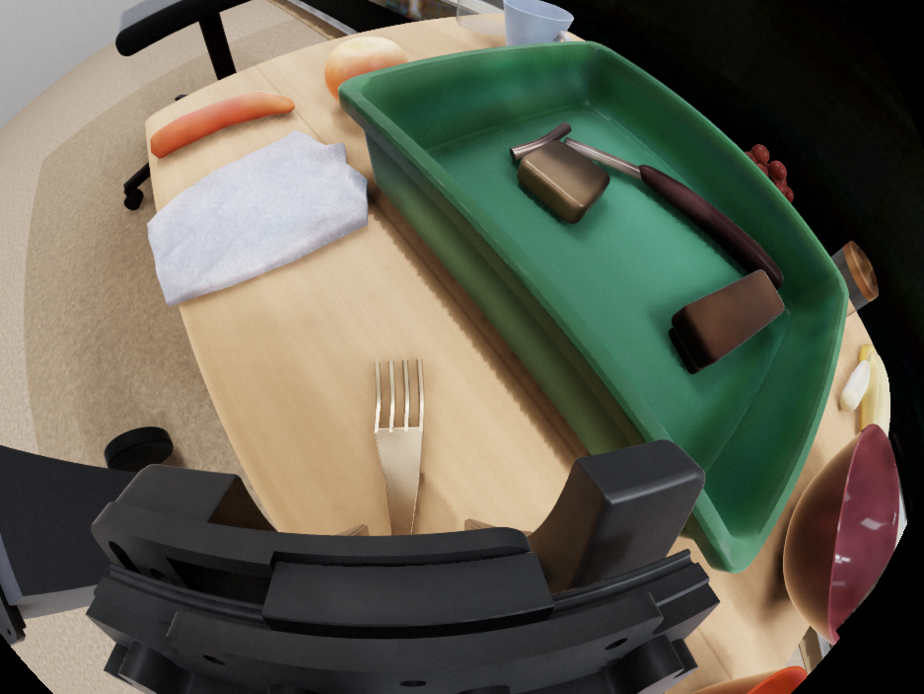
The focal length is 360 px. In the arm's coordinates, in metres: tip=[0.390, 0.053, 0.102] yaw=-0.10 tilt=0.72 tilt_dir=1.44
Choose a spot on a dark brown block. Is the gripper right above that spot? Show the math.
Dark brown block: at (693, 332)
Where the gripper would land: (415, 527)
Gap right in the image ≈ 0.162 m
Gap up in the image ≈ 0.078 m
Image right, in the arm's axes = (cos(yaw), sin(yaw)) = (cos(-0.10), sin(-0.10)) = (0.995, -0.100)
Image up, in the arm's axes = (-sin(yaw), cos(yaw)) = (0.100, 0.995)
Move = gap right × image right + gap up × image up = 0.162 × (0.995, -0.100) + 0.078 × (0.100, 0.995) = (0.169, 0.061) m
Target = tip + move = (0.390, 0.053) + (0.169, 0.061) = (0.559, 0.114) m
Distance to move = √(0.169² + 0.061²) = 0.180 m
Lined up (within 0.02 m)? 0.180 ≥ 0.02, so no
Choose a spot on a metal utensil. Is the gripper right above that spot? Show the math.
Metal utensil: at (396, 458)
Where the gripper would land: (415, 527)
Gap right in the image ≈ -0.006 m
Gap up in the image ≈ 0.033 m
Image right, in the arm's axes = (cos(yaw), sin(yaw)) = (cos(-0.10), sin(-0.10)) = (0.995, -0.100)
Image up, in the arm's axes = (-sin(yaw), cos(yaw)) = (0.100, 0.995)
Move = gap right × image right + gap up × image up = -0.006 × (0.995, -0.100) + 0.033 × (0.100, 0.995) = (-0.003, 0.033) m
Target = tip + move = (0.390, 0.053) + (-0.003, 0.033) = (0.387, 0.086) m
Distance to move = √((-0.003)² + 0.033²) = 0.033 m
Lined up (within 0.02 m)? 0.033 ≥ 0.02, so no
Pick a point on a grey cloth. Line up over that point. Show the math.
Grey cloth: at (218, 238)
Where the gripper would land: (415, 527)
Gap right in the image ≈ -0.118 m
Gap up in the image ≈ 0.163 m
Image right, in the arm's axes = (cos(yaw), sin(yaw)) = (cos(-0.10), sin(-0.10)) = (0.995, -0.100)
Image up, in the arm's axes = (-sin(yaw), cos(yaw)) = (0.100, 0.995)
Move = gap right × image right + gap up × image up = -0.118 × (0.995, -0.100) + 0.163 × (0.100, 0.995) = (-0.101, 0.174) m
Target = tip + move = (0.390, 0.053) + (-0.101, 0.174) = (0.289, 0.227) m
Distance to move = √((-0.101)² + 0.174²) = 0.201 m
Lined up before the move (within 0.02 m)? 0.201 ≥ 0.02, so no
